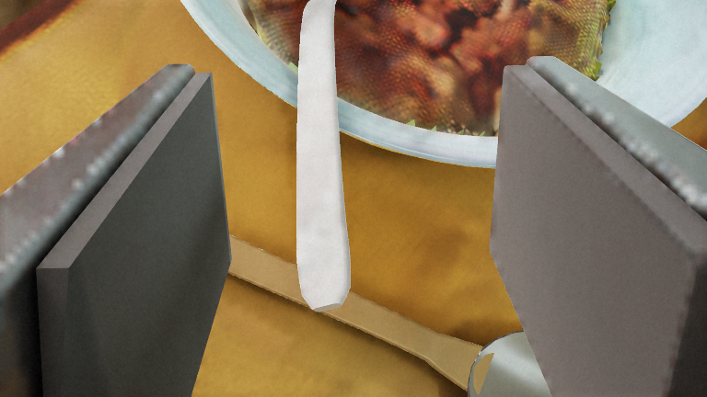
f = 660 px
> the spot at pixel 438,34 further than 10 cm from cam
Yes.
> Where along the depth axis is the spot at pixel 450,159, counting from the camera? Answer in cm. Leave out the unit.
15.3
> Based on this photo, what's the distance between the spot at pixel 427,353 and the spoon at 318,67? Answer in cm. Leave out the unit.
7.9
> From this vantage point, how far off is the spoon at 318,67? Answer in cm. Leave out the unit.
15.3
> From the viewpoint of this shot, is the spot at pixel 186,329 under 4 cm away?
No.
